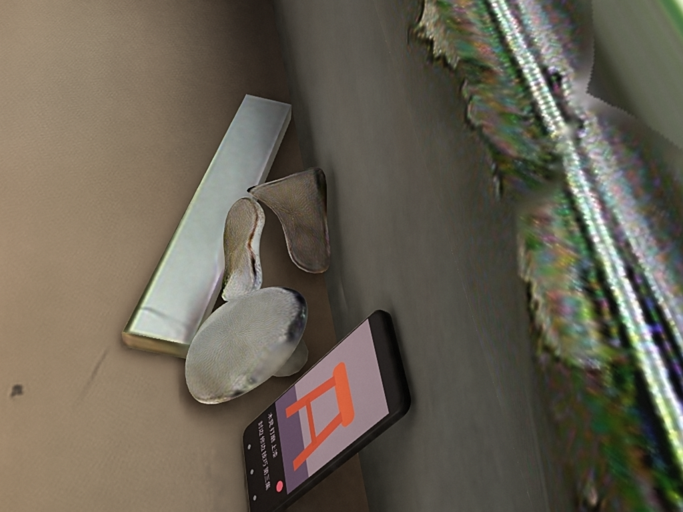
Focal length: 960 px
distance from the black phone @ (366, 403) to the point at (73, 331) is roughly 26.5 cm
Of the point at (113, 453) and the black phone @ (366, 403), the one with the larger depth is the point at (113, 453).
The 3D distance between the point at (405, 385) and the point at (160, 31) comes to 56.7 cm.
